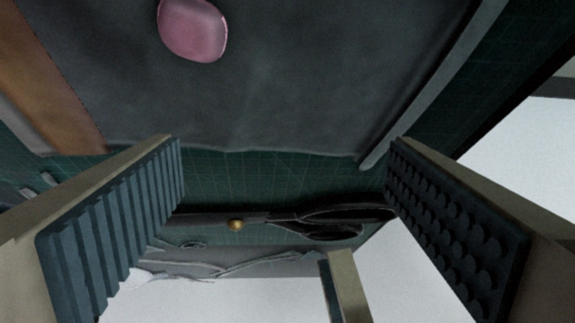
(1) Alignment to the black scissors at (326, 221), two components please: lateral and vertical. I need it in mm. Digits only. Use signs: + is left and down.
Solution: -35, 92
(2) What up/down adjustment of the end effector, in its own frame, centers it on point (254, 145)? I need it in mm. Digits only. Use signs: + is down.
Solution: 14
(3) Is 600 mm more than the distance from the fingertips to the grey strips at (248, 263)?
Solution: Yes
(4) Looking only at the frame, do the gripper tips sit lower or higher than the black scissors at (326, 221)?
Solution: Higher
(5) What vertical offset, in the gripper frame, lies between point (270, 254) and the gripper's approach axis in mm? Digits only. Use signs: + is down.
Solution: 201
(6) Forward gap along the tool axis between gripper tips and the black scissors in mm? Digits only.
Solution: 119
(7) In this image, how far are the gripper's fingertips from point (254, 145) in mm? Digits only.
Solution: 70
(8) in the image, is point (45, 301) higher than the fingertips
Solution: No
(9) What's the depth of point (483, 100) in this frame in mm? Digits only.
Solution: 149
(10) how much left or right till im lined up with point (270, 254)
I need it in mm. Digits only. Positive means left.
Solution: 15
